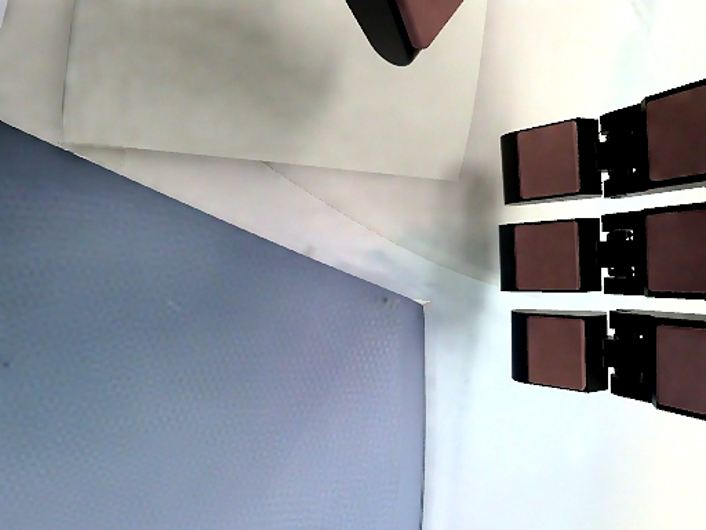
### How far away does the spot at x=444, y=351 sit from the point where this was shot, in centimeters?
approximately 19.0 centimeters

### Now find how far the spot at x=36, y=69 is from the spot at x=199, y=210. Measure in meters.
approximately 0.063 meters

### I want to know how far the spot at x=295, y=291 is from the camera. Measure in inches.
approximately 6.6 inches

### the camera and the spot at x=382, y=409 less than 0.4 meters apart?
yes

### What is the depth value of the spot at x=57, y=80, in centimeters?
approximately 12.9 centimeters

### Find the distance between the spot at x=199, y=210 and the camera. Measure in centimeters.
approximately 15.1 centimeters

